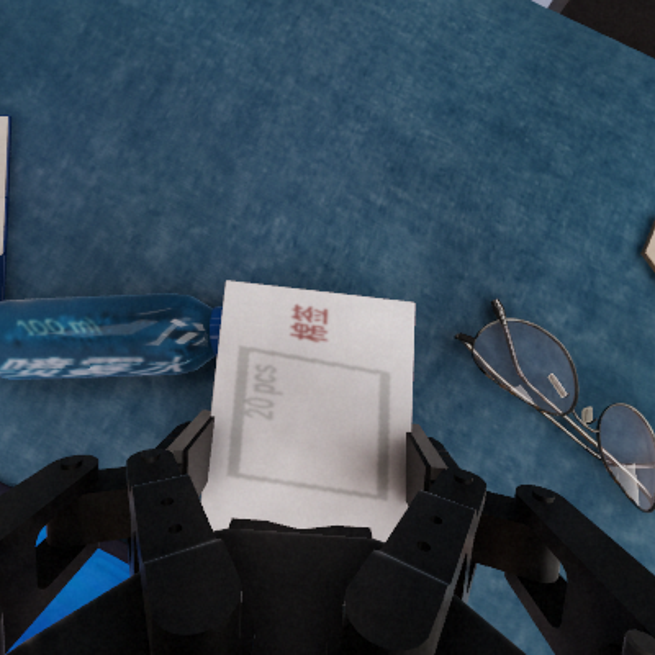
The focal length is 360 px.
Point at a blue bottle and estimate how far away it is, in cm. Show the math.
Location: (35, 344)
Edges: (93, 296), (96, 376)
Apparent size = √((96 - 93)² + (376 - 296)²) = 80 px
Physical size ≈ 4.0 cm
Depth = focal length · physical size / apparent size = 360 · 4.0 / 80 = 18.0 cm
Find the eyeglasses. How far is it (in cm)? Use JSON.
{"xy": [516, 369], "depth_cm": 18.6}
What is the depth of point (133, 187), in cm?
21.7
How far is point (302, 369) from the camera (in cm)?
13.7
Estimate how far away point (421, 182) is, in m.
0.21
